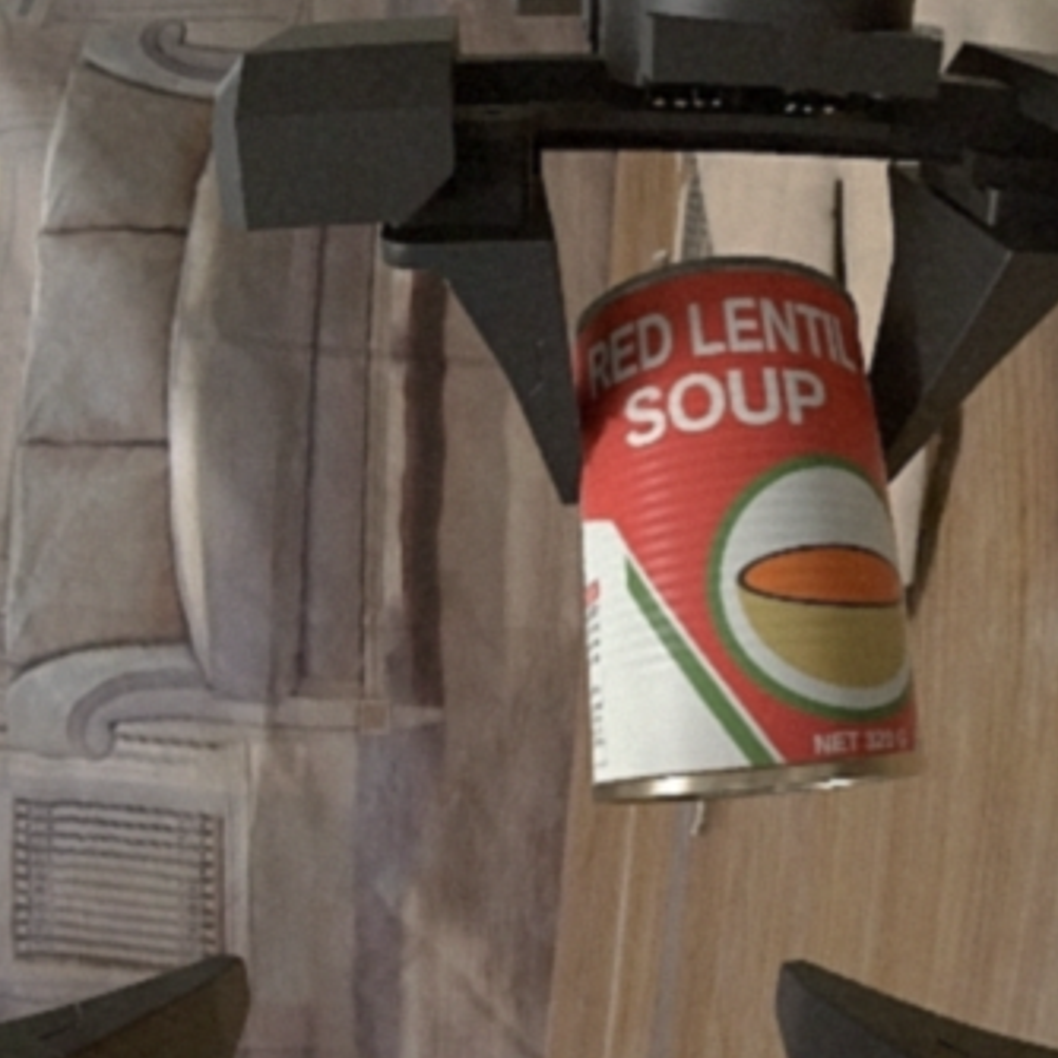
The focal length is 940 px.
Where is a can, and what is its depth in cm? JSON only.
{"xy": [736, 669], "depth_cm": 15.4}
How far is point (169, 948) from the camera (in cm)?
66.3
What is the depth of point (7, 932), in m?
0.645
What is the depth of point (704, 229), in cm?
52.2
